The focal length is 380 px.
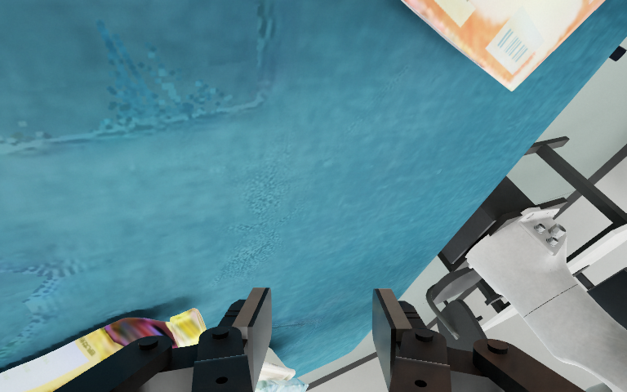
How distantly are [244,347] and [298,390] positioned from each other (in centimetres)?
58.8

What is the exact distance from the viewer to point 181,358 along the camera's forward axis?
0.346 ft

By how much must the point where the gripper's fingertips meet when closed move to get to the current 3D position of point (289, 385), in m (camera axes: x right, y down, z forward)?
(-0.042, 0.258, 0.458)

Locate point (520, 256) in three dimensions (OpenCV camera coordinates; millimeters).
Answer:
(363, 107, 659)

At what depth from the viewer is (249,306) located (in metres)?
0.13

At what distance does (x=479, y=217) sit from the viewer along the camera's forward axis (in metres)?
0.68

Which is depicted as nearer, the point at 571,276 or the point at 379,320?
the point at 379,320

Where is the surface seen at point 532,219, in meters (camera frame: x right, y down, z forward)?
(0.414, 0.044, 0.710)

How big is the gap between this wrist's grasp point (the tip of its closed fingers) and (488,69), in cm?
17.6

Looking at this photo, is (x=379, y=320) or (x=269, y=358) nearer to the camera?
(x=379, y=320)

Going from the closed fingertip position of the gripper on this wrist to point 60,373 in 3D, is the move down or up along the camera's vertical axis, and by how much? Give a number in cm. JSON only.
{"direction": "down", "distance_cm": 9.9}

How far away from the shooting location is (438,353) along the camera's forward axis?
9.9 cm

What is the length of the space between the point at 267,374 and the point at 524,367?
0.50 metres

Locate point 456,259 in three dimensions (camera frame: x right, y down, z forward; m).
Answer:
(0.286, 0.126, 0.750)

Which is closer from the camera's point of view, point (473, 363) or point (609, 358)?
point (473, 363)

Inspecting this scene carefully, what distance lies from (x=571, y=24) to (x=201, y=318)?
1.222ft

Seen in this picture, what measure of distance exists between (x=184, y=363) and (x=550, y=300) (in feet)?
2.24

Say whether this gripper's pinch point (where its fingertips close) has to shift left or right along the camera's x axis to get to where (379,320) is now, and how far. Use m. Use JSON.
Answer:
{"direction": "right", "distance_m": 0.021}

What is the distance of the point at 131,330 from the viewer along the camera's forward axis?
329 millimetres

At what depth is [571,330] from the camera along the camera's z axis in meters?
0.60

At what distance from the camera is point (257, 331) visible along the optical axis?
4.88 inches

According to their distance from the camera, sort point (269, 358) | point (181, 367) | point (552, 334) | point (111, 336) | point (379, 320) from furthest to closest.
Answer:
point (552, 334), point (269, 358), point (111, 336), point (379, 320), point (181, 367)

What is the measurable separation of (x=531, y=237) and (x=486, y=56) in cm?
55.1

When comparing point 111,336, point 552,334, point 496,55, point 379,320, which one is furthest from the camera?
point 552,334

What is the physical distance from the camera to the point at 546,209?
2.347 ft

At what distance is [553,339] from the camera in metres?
0.62

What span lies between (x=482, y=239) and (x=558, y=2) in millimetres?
547
